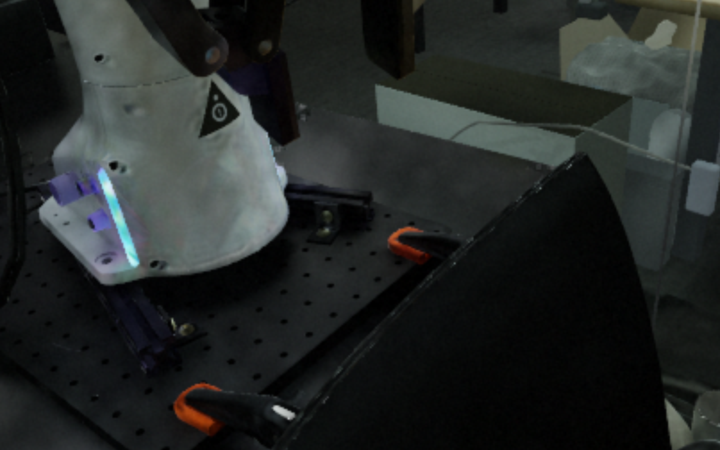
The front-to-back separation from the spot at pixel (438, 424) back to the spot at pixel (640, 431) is 0.163 metres.
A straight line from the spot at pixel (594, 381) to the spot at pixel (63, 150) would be 0.438 metres long.
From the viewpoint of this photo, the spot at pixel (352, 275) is 0.590 metres away.
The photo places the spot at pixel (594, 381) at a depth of 0.565 metres.
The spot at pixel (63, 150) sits 0.597 metres from the camera.
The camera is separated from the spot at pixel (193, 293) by 0.593 metres.
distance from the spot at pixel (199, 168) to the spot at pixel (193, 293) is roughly 0.110 metres
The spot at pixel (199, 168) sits 0.535 metres from the camera.
